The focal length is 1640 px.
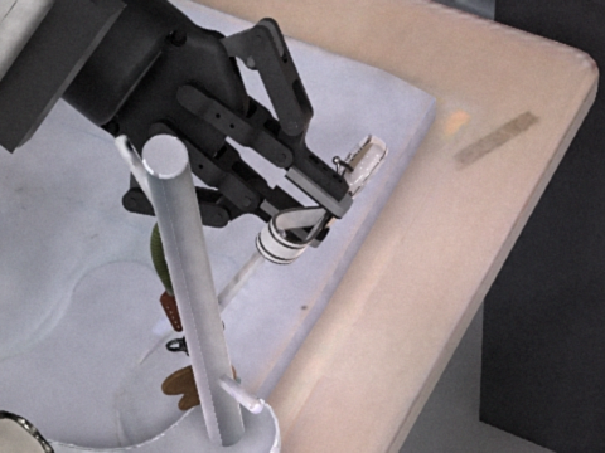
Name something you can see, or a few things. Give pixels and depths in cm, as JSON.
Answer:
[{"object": "white key stand", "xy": [251, 417], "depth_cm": 93.3}, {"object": "white car key fob", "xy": [270, 247], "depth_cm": 80.5}]

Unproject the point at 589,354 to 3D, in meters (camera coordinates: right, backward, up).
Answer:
(0.257, -1.469, -0.115)

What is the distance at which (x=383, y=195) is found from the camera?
3.457 ft

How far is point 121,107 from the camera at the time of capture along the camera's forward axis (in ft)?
2.812

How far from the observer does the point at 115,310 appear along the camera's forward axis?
100.3 centimetres

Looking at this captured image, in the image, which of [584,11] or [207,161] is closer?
[207,161]

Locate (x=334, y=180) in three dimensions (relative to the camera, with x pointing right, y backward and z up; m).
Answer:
(0.017, -0.857, 0.024)

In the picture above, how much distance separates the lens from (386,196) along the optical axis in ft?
3.477

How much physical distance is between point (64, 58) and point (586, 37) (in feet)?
1.629

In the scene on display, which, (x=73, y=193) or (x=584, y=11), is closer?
(x=73, y=193)

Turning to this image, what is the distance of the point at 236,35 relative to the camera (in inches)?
33.10

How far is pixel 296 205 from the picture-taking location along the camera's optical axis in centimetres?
87.7

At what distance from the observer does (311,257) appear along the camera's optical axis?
101.7cm

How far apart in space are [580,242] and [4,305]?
0.535 m

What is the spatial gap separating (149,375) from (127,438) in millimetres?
43

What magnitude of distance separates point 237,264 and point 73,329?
108 millimetres

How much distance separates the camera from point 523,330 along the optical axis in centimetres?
149.2

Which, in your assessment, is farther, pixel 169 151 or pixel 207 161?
pixel 207 161
